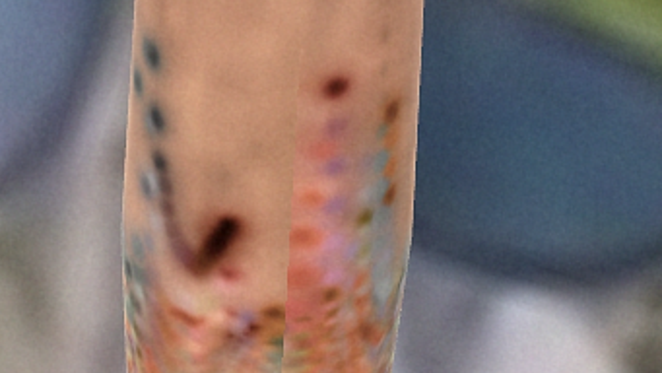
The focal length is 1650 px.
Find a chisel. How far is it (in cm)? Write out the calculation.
Location: (309, 331)
Opposite edges: (130, 64), (419, 78)
Apparent size = √((419 - 130)² + (78 - 64)²) = 289 px
Physical size ≈ 2.4 cm
Distance = focal length × physical size / apparent size = 1650 × 2.4 / 289 = 13.7 cm
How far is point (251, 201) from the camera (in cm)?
13.2
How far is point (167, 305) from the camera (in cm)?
14.0
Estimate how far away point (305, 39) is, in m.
0.126
